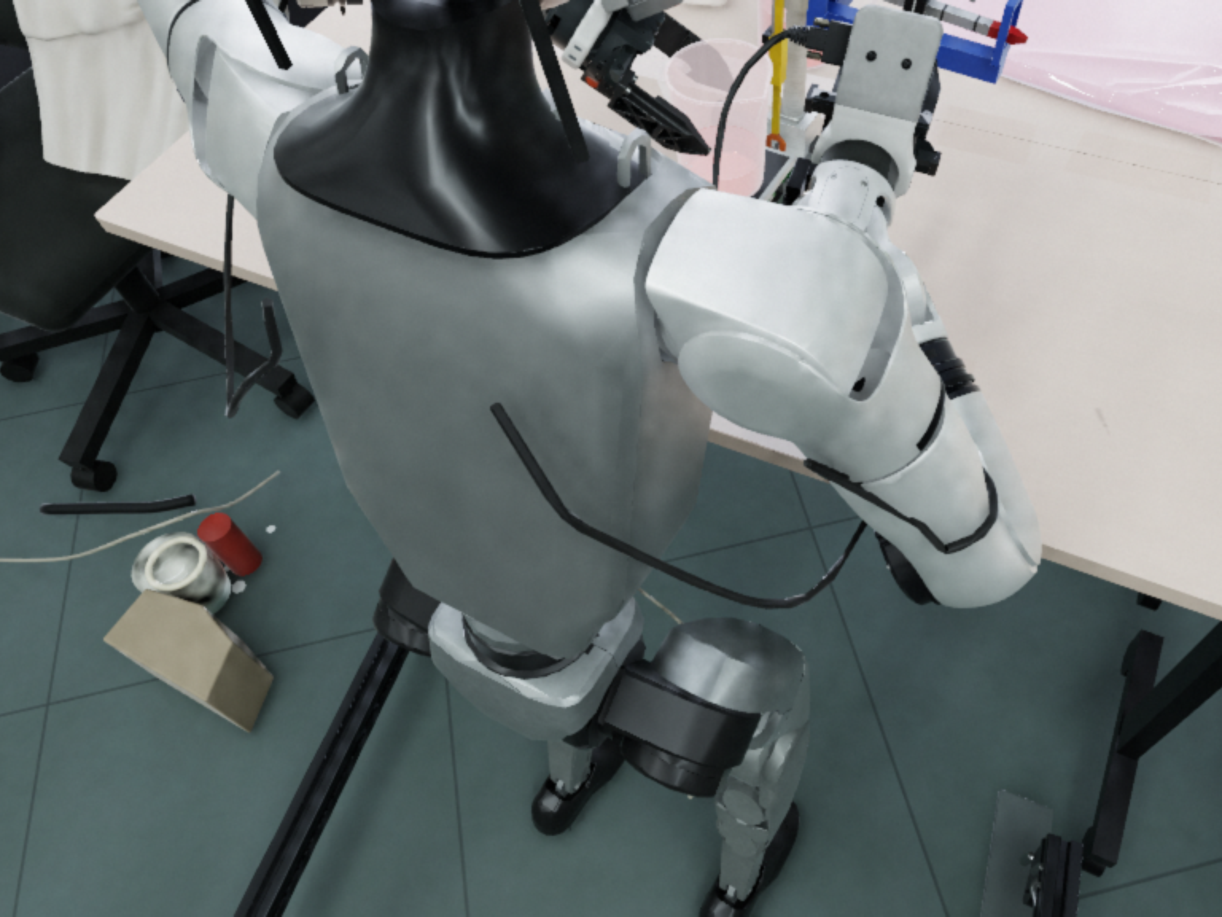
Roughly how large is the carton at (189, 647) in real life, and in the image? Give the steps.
True size ~ 22.8 cm
Edges: (130, 608), (265, 698)
Apparent size = sqrt((265 - 130)**2 + (698 - 608)**2) = 162 px
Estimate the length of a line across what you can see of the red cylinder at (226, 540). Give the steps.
True size ~ 11.9 cm
Edges: (205, 517), (254, 570)
Apparent size = sqrt((254 - 205)**2 + (570 - 517)**2) = 72 px
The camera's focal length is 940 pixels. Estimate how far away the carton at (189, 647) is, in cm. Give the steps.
Distance = focal length * true size / apparent size = 940 * 22.8 / 162 = 132.3 cm
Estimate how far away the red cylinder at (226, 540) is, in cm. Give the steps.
Distance = focal length * true size / apparent size = 940 * 11.9 / 72 = 155.4 cm
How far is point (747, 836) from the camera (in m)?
1.04
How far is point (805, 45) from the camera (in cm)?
54.3
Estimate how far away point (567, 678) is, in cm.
62.8
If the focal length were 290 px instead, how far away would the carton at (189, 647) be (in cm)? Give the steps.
Distance = focal length * true size / apparent size = 290 * 22.8 / 162 = 40.8 cm
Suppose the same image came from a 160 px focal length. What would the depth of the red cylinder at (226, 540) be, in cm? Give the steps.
Distance = focal length * true size / apparent size = 160 * 11.9 / 72 = 26.4 cm
